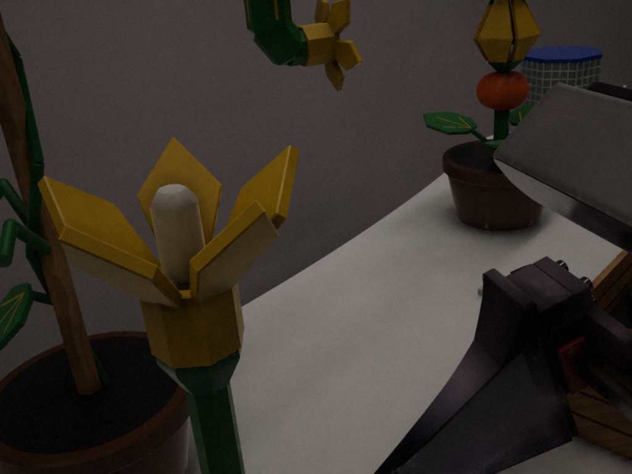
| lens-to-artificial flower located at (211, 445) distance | 123 mm |
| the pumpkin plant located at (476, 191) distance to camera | 470 mm |
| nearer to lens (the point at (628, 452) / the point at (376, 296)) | the point at (628, 452) |
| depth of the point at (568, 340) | 206 mm |
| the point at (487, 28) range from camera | 441 mm |
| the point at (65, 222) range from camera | 105 mm |
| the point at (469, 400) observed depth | 198 mm |
